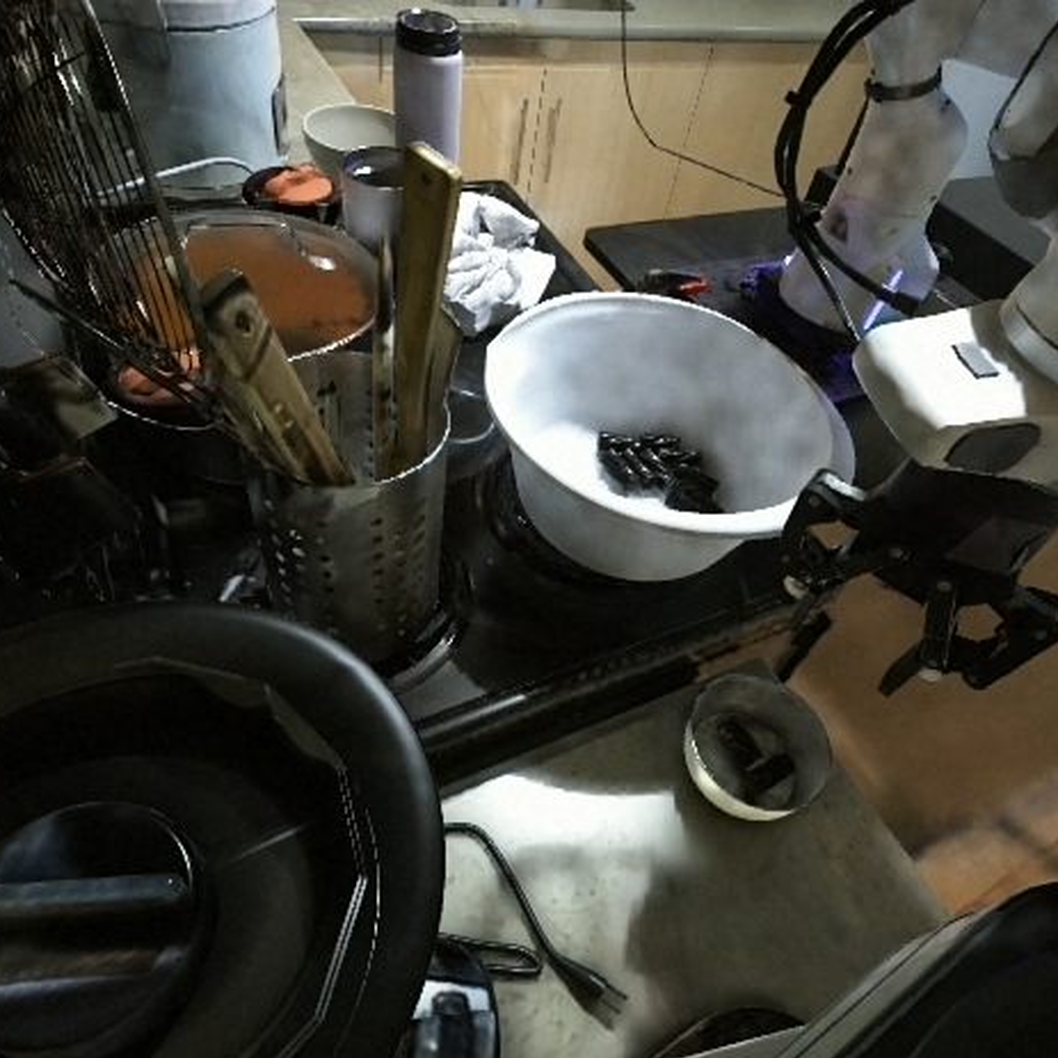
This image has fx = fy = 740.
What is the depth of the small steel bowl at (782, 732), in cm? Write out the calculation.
Real size ≈ 11.5 cm
Edges: (685, 747), (831, 747)
Apparent size = 831 - 685 = 146 px
Depth = focal length * real size / apparent size = 740 * 11.5 / 146 = 58.3 cm
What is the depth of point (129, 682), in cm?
20.0
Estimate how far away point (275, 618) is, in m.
0.22
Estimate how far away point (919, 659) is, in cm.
41.3
